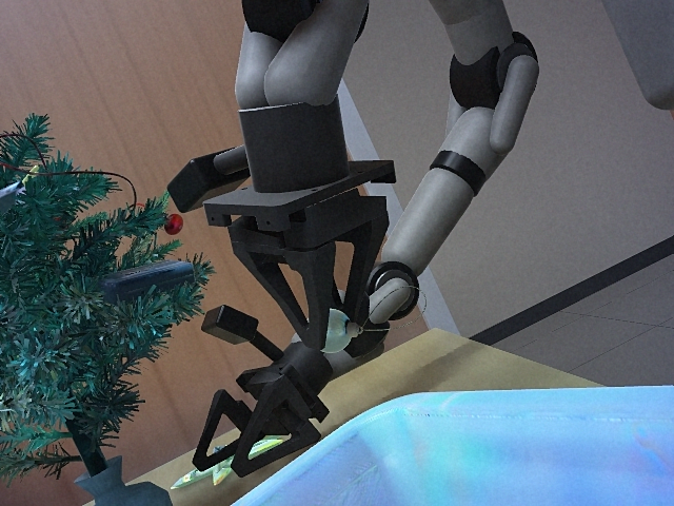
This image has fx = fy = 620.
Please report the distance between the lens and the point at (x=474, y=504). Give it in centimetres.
Seen from the camera, the point at (x=474, y=504) lies at a depth of 25.7 cm.

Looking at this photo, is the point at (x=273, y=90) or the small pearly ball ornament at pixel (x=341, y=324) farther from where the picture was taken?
Ranking the point at (x=273, y=90) and the small pearly ball ornament at pixel (x=341, y=324) by depth, the farther comes out as the small pearly ball ornament at pixel (x=341, y=324).

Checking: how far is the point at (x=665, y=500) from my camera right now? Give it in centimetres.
The image puts the point at (x=665, y=500) at a depth of 18.3 cm.

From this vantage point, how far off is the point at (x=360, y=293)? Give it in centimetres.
The distance from the camera to the point at (x=360, y=293) is 38.6 cm.

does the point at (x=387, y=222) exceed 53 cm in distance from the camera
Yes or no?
No

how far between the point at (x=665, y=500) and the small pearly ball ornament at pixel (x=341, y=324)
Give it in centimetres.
distance from the point at (x=665, y=500) to the small pearly ball ornament at pixel (x=341, y=324) is roughly 22.0 cm

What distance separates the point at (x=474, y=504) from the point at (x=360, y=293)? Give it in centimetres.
The distance of the point at (x=474, y=504) from the point at (x=360, y=293) is about 15.6 cm.

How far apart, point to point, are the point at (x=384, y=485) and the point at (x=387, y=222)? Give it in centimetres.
In the real scene, the point at (x=384, y=485) and the point at (x=387, y=222) are separated by 15.1 cm, point to point.

